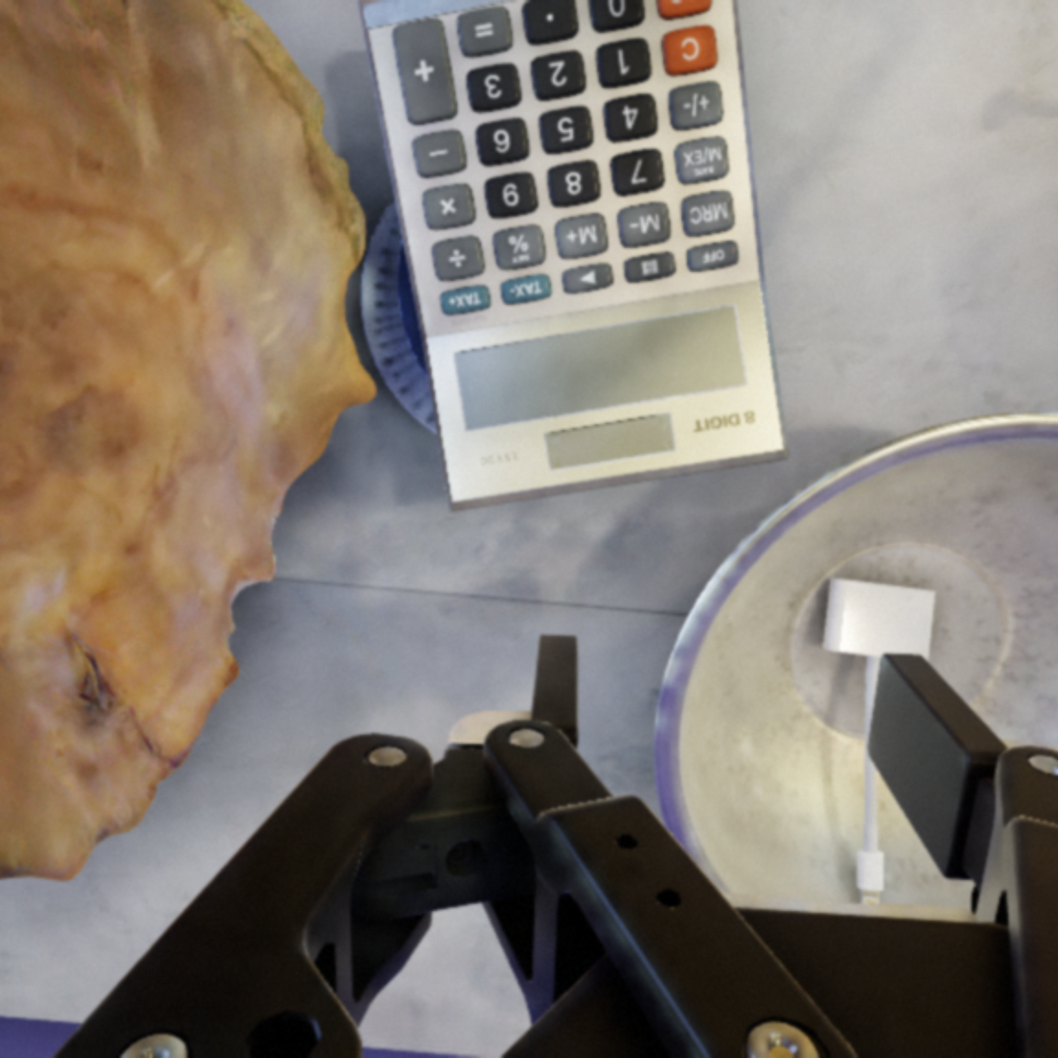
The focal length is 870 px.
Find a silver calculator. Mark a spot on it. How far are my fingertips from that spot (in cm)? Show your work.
Where the fingertips would meet: at (719, 681), depth ≈ 16.7 cm
Silver calculator: at (570, 144), depth ≈ 24.0 cm
Ahead = object depth - fingertip depth = 24.0 - 16.7 = 7.3 cm
Right of the fingertips ≈ -2.6 cm
Down from the fingertips ≈ -13.5 cm
Straight-line distance = sqrt(ahead^2 + right^2 + down^2) = sqrt(7.3^2 + (-2.6)^2 + (-13.5)^2) = 15.6 cm
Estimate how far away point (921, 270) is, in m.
0.294
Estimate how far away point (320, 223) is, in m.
0.253
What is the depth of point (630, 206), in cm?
24.5
